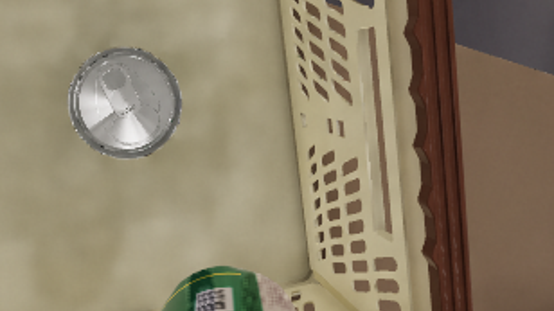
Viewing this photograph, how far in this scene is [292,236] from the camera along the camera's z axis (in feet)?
1.558

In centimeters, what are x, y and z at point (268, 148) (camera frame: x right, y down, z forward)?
(-0.6, -0.5, 46.3)

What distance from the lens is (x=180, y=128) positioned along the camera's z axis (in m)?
0.445

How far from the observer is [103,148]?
12.19 inches

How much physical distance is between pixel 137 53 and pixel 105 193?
0.511ft

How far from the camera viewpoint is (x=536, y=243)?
0.537m

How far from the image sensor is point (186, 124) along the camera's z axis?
1.462ft

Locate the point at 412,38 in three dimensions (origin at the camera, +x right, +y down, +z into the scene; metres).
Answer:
(0.054, -0.046, 0.267)

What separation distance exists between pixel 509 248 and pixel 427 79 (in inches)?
12.24

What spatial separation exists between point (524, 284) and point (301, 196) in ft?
0.685

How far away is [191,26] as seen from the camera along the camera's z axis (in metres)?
0.439

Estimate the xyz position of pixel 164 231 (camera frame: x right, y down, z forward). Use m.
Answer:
(-0.078, 0.052, 0.450)

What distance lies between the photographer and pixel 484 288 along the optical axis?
0.530 m

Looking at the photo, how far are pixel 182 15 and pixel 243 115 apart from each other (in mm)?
78

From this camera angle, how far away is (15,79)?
1.358 ft

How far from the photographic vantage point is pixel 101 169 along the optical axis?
1.425 feet
